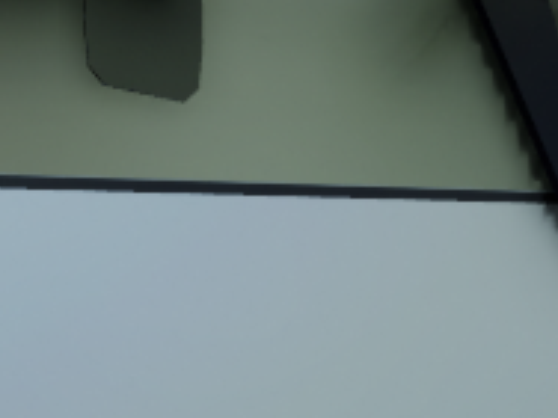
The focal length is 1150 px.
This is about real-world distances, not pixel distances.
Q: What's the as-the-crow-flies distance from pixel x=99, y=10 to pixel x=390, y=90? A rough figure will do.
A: ~8 cm
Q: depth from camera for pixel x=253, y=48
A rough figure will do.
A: ~27 cm
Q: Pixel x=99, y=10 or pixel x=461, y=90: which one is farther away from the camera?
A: pixel x=461, y=90
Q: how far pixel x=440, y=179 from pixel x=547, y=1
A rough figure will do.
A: ~5 cm
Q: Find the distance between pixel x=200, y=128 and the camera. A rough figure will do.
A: ~27 cm
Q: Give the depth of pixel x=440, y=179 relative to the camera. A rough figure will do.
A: ~29 cm
